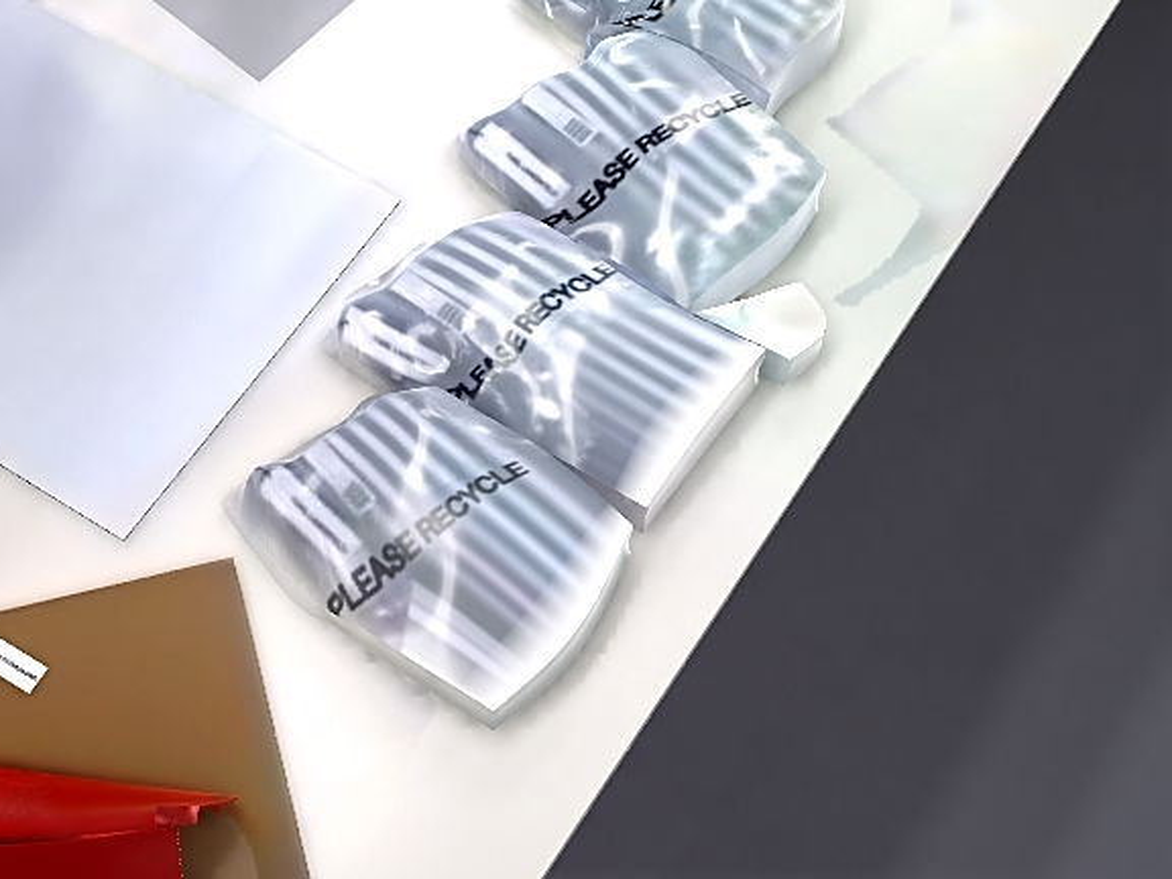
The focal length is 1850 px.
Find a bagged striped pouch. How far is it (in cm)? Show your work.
Position in the image: (560, 308)
Opposite edges: (419, 244), (733, 415)
Span in the image = sqrt((733 - 419)^2 + (415 - 244)^2) = 358 px
True span ≈ 35.1 cm
Depth = focal length * true span / span in the image = 1850 * 35.1 / 358 = 181.4 cm
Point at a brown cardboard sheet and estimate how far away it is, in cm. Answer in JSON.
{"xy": [186, 668], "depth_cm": 171.9}
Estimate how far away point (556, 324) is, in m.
1.789
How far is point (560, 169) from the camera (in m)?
1.910
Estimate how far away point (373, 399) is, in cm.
181.4
